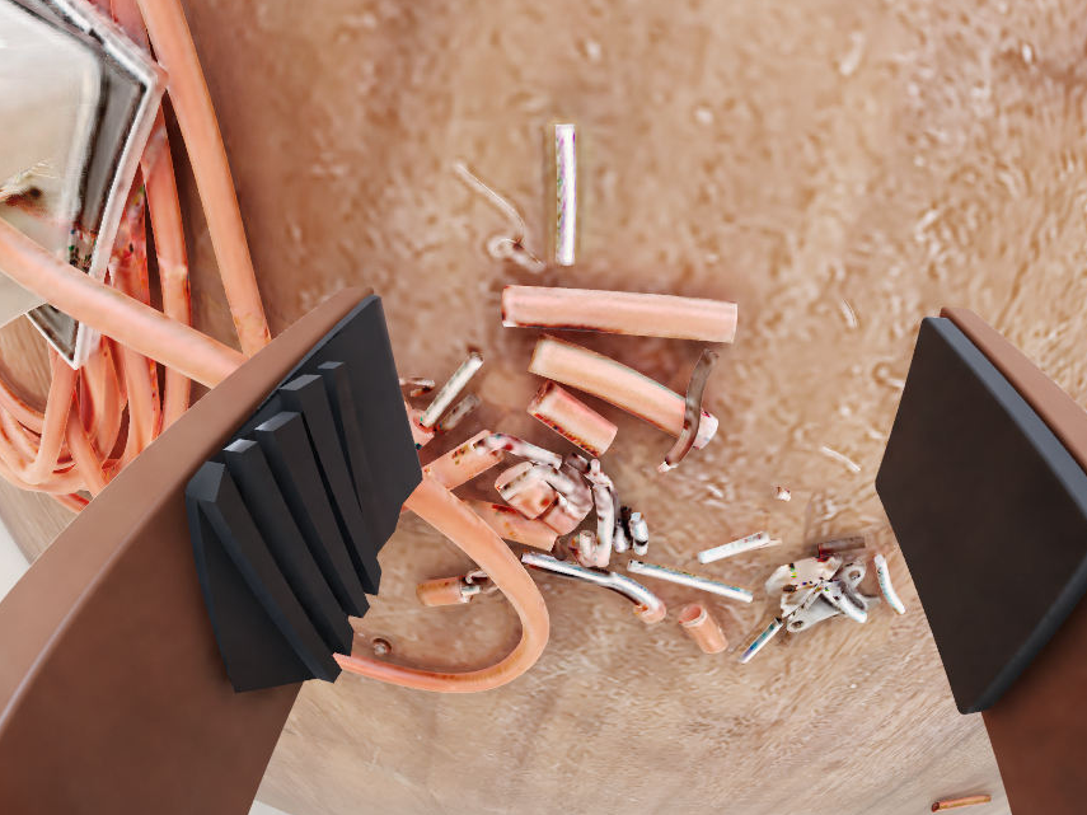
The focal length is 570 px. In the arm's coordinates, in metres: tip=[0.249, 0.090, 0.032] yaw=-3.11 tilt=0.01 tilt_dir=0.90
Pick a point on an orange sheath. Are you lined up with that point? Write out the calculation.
Orange sheath: pixel (696, 319)
Where the gripper would land: (657, 269)
Offset right in the image ≈ 0.007 m
Offset up in the image ≈ -0.007 m
Image right, in the arm's axes = (cos(yaw), sin(yaw)) = (cos(-3.11), sin(-3.11)) = (-1.000, -0.032)
Image up, in the arm's axes = (-sin(yaw), cos(yaw)) = (0.032, -1.000)
Move = offset right × image right + offset up × image up = 0.007 × (-1.000, -0.032) + (-0.007) × (0.032, -1.000) = (-0.007, 0.007) m
New position = tip + move = (0.249, 0.090) + (-0.007, 0.007) = (0.242, 0.097) m
Distance to move = √((-0.007)² + 0.007²) = 0.010 m
Lined up (within 0.02 m)? 0.010 < 0.02, so yes
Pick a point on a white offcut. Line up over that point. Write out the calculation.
White offcut: pixel (570, 137)
Where the gripper would land: (657, 269)
Offset right in the image ≈ -0.015 m
Offset up in the image ≈ 0.024 m
Image right, in the arm's axes = (cos(yaw), sin(yaw)) = (cos(-3.11), sin(-3.11)) = (-1.000, -0.032)
Image up, in the arm's axes = (-sin(yaw), cos(yaw)) = (0.032, -1.000)
Move = offset right × image right + offset up × image up = -0.015 × (-1.000, -0.032) + 0.024 × (0.032, -1.000) = (0.016, -0.024) m
New position = tip + move = (0.249, 0.090) + (0.016, -0.024) = (0.265, 0.066) m
Distance to move = √(0.016² + (-0.024)²) = 0.029 m
Lined up to begin with (within 0.02 m)? 0.029 ≥ 0.02, so no
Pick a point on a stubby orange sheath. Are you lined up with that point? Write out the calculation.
Stubby orange sheath: pixel (572, 416)
Where the gripper would land: (657, 269)
Offset right in the image ≈ -0.016 m
Offset up in the image ≈ -0.030 m
Image right, in the arm's axes = (cos(yaw), sin(yaw)) = (cos(-3.11), sin(-3.11)) = (-1.000, -0.032)
Image up, in the arm's axes = (-sin(yaw), cos(yaw)) = (0.032, -1.000)
Move = offset right × image right + offset up × image up = -0.016 × (-1.000, -0.032) + (-0.030) × (0.032, -1.000) = (0.015, 0.031) m
New position = tip + move = (0.249, 0.090) + (0.015, 0.031) = (0.264, 0.121) m
Distance to move = √(0.015² + 0.031²) = 0.034 m
Lined up (within 0.02 m)? 0.034 ≥ 0.02, so no
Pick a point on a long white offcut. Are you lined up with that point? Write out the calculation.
Long white offcut: pixel (720, 590)
Where the gripper would land: (657, 269)
Offset right in the image ≈ 0.021 m
Offset up in the image ≈ -0.088 m
Image right, in the arm's axes = (cos(yaw), sin(yaw)) = (cos(-3.11), sin(-3.11)) = (-1.000, -0.032)
Image up, in the arm's axes = (-sin(yaw), cos(yaw)) = (0.032, -1.000)
Move = offset right × image right + offset up × image up = 0.021 × (-1.000, -0.032) + (-0.088) × (0.032, -1.000) = (-0.024, 0.087) m
New position = tip + move = (0.249, 0.090) + (-0.024, 0.087) = (0.225, 0.177) m
Distance to move = √((-0.024)² + 0.087²) = 0.090 m
Lined up (within 0.02 m)? 0.090 ≥ 0.02, so no
